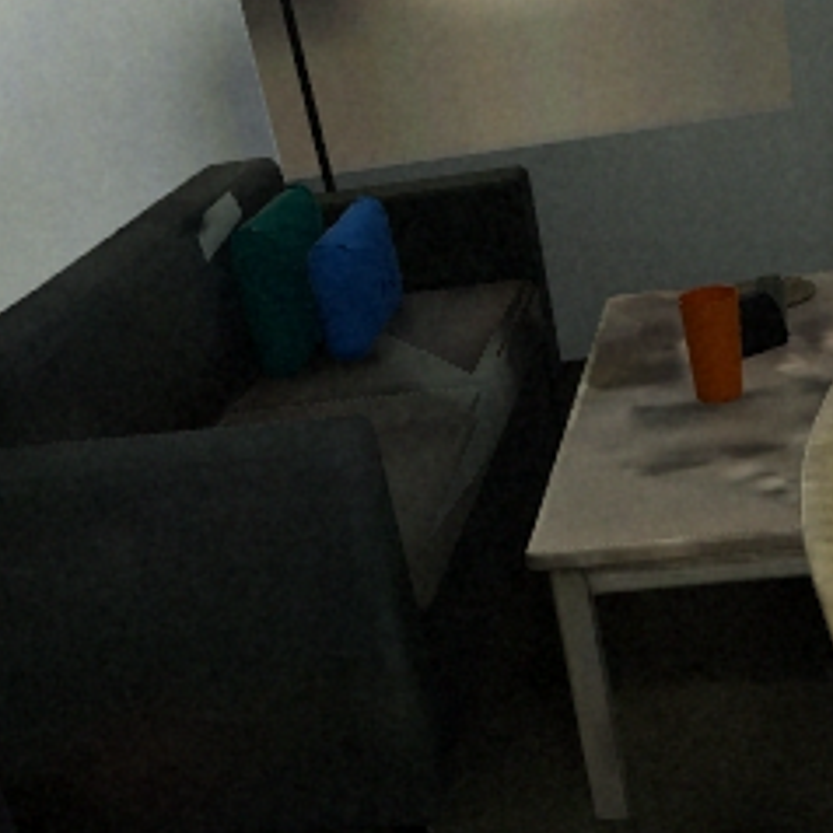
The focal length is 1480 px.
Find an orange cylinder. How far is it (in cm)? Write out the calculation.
Pixel: (705, 365)
Edge pixels: (707, 287), (716, 402)
Size in pixels = sqrt((716 - 707)**2 + (402 - 287)**2) = 115 px
Physical size ~ 17.6 cm
Distance = focal length * physical size / size in pixels = 1480 * 17.6 / 115 = 226.5 cm
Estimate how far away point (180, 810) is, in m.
2.15
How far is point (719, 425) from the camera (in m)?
2.19
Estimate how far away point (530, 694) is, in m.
2.48
